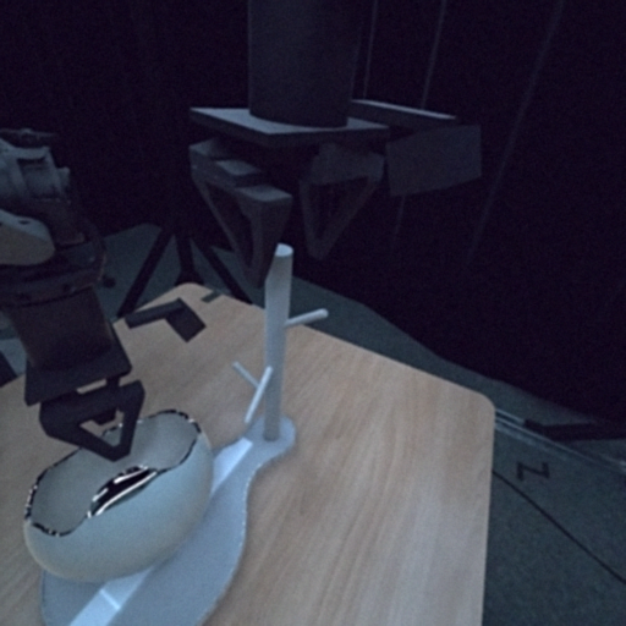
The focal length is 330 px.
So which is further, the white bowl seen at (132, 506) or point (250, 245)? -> Point (250, 245)
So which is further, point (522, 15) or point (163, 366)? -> Point (522, 15)
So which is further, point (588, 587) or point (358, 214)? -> Point (358, 214)
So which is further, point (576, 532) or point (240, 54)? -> Point (240, 54)
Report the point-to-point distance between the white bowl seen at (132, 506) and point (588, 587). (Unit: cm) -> 116.6 centimetres
